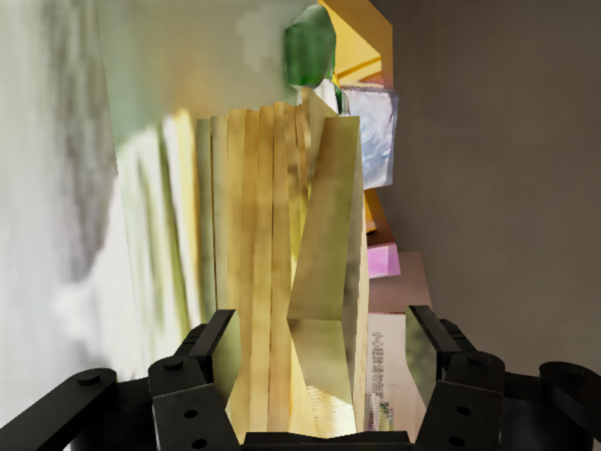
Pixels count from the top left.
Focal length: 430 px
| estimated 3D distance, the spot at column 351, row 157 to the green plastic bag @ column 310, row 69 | 8.4 inches. |
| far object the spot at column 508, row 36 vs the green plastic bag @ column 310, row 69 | The spot at column 508, row 36. |
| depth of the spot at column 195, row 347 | 4.7 inches. |
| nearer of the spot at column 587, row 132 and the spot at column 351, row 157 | The spot at column 351, row 157. |
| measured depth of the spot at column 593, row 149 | 51.5 inches. |
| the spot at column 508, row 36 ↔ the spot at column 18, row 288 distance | 57.8 inches. |
